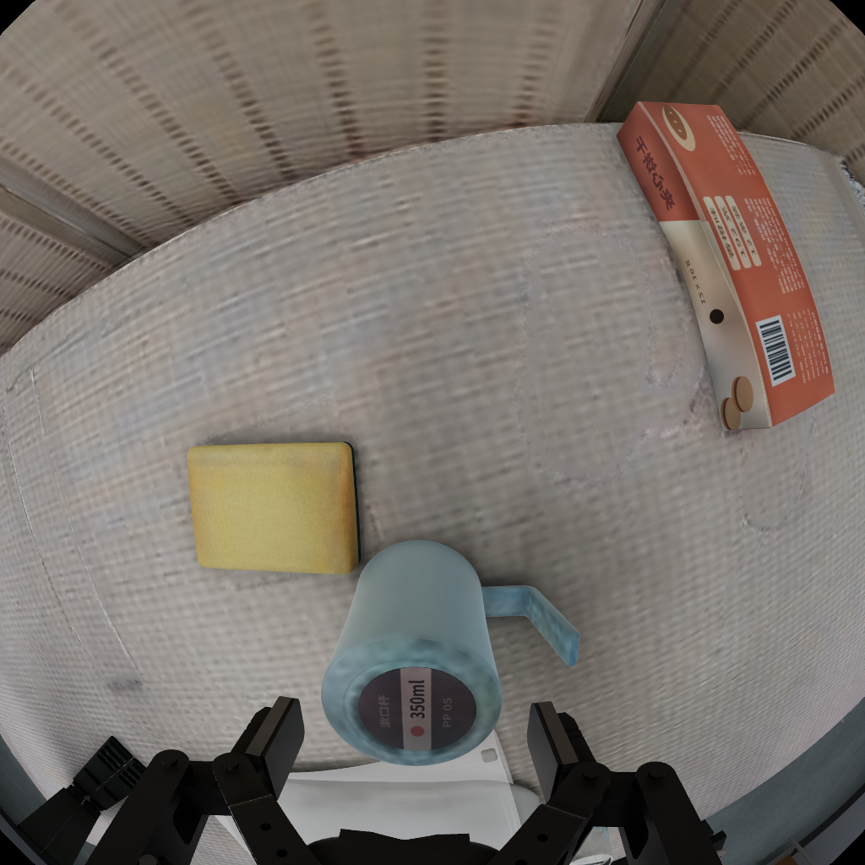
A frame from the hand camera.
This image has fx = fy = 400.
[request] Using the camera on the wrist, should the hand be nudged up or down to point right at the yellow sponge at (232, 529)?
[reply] up
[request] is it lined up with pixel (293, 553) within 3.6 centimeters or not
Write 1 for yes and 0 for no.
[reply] 0
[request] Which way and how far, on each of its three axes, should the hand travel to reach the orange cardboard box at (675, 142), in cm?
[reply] 16.3 right, 29.5 up, 4.6 forward
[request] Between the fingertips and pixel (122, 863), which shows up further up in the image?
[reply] the fingertips
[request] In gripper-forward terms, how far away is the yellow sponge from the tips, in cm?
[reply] 7.2
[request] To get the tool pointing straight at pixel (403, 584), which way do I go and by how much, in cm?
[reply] 0.6 left, 4.2 up
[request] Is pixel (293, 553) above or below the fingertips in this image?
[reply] above
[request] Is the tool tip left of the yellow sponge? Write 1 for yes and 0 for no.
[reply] 0
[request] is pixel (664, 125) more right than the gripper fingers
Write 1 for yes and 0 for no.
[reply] 1
